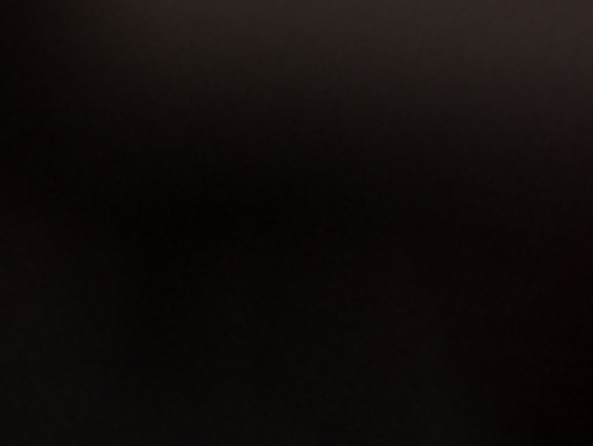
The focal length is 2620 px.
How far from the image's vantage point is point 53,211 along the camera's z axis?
34.6cm

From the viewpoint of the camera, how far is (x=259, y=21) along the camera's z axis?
1.113ft

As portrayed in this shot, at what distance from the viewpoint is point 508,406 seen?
1.155 feet

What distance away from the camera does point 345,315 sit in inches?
13.75

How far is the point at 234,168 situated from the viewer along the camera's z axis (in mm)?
344

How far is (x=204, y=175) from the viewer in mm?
345

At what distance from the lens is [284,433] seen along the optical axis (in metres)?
0.354

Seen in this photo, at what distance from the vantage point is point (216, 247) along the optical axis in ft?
1.139

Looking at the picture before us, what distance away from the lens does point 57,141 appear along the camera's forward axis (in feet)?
1.129
